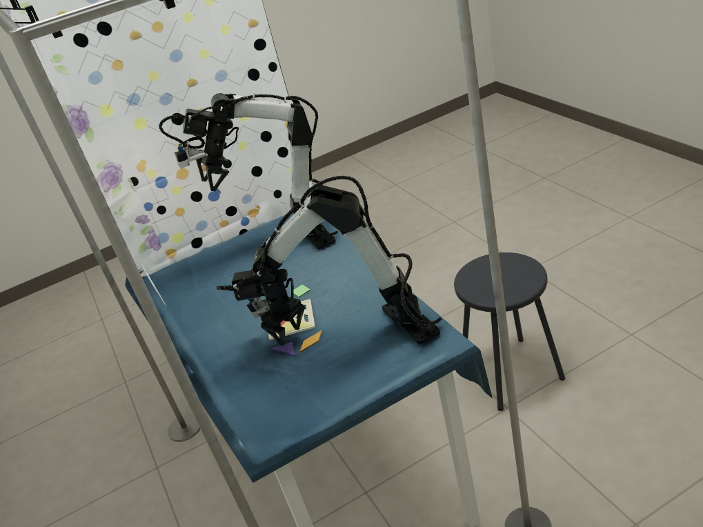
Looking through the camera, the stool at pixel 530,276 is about 2.4 m away.
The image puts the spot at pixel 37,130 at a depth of 2.1 m.
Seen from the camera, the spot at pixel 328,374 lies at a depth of 1.8 m.
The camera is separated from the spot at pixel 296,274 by 2.2 m.
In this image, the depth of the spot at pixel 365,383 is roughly 1.7 m.
